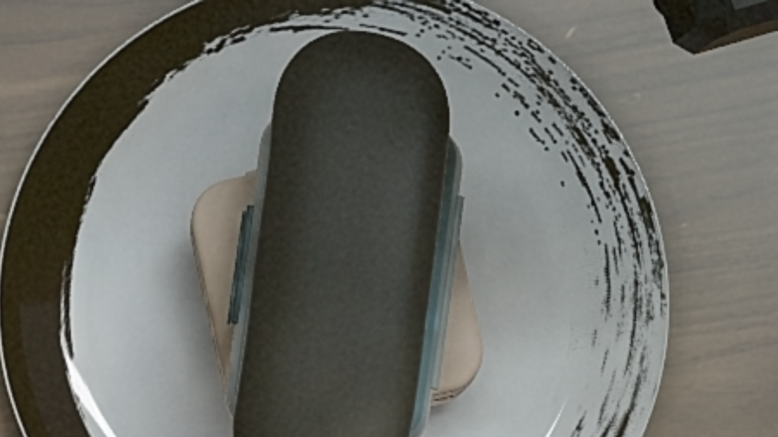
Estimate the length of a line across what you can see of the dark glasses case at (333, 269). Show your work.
Real span ~ 6.3 cm
Edges: (254, 259), (432, 282)
Span in pixels = sqrt((432 - 254)**2 + (282 - 259)**2) = 179 px
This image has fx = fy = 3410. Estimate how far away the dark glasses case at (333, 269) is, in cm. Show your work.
Depth = focal length * real span / span in pixels = 3410 * 6.3 / 179 = 120.0 cm
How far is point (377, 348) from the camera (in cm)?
119.2
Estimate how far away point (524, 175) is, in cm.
132.7
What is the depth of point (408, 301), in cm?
119.3
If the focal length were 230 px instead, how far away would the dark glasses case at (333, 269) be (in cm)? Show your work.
Depth = focal length * real span / span in pixels = 230 * 6.3 / 179 = 8.1 cm
